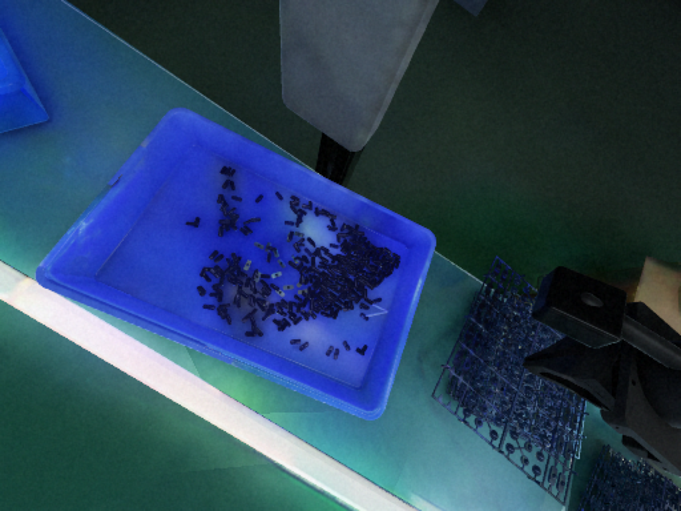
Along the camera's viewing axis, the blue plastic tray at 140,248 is 36.4 cm out.
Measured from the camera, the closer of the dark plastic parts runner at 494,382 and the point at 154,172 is the dark plastic parts runner at 494,382.
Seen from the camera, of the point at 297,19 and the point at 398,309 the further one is the point at 398,309.
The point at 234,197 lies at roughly 40.7 cm from the camera.
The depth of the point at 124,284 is 34.9 cm.
